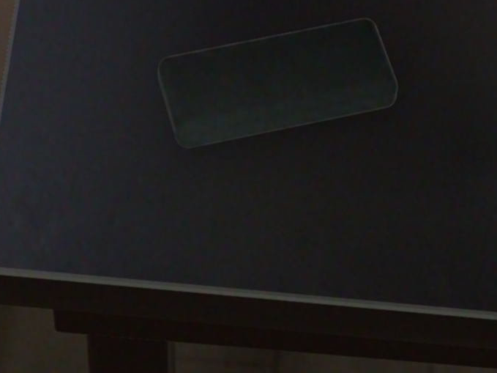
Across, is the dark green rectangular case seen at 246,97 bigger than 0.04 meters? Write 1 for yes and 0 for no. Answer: 1
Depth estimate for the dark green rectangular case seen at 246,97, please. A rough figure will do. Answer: That's 1.6 meters.
